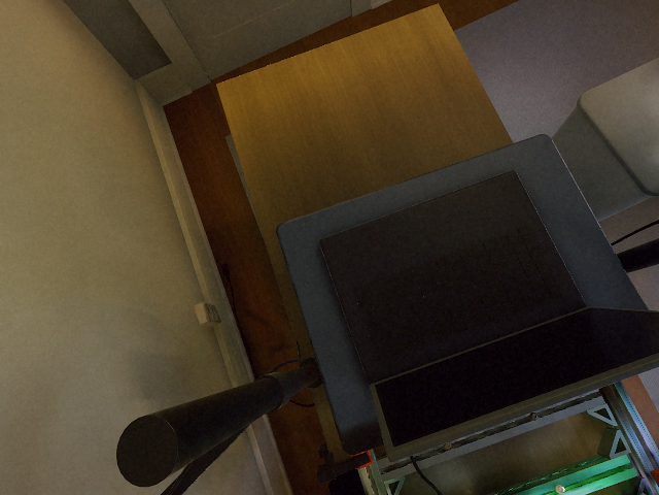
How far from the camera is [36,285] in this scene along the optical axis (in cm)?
66.8

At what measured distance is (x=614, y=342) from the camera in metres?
0.38

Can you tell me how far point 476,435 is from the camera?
68.0 centimetres

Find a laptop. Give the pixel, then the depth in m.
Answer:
(446,322), 0.569 m

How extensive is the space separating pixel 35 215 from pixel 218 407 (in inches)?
28.38

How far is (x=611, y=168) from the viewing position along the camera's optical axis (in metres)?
1.26

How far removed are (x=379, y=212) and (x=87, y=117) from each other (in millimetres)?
1005

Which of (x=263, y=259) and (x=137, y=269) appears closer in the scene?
(x=137, y=269)

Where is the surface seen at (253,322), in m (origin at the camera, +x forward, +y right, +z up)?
(1.547, -0.315, -0.311)

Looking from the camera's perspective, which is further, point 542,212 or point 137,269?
point 137,269

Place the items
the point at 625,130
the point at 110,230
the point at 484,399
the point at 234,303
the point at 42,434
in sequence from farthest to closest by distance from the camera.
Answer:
the point at 234,303 > the point at 625,130 > the point at 110,230 > the point at 42,434 > the point at 484,399

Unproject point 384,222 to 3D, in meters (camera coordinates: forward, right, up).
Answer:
(0.616, 0.091, 0.042)

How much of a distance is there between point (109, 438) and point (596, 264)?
893 millimetres

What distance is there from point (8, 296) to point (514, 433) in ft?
2.92

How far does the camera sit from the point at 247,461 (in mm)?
1183

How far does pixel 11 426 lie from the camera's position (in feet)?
1.71

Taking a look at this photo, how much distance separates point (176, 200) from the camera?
1.53 meters

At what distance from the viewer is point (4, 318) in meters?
0.58
